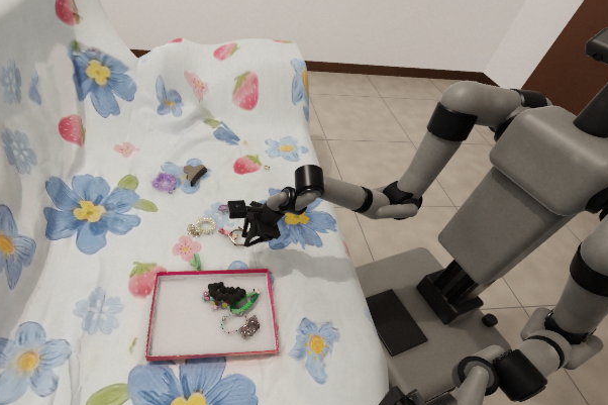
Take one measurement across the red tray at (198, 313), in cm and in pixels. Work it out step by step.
Real span ≈ 30.1 cm
Opposite edges: (149, 316), (273, 309)
Span in pixels = √((273 − 149)² + (316 − 309)²) = 124 px
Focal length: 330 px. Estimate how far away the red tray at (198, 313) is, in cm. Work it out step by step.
Depth = focal length × real span / span in pixels = 330 × 30.1 / 124 = 80.1 cm
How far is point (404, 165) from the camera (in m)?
2.046
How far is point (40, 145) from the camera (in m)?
0.896
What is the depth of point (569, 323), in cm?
65.3
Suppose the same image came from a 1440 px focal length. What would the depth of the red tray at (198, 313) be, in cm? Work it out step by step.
Depth = focal length × real span / span in pixels = 1440 × 30.1 / 124 = 349.5 cm
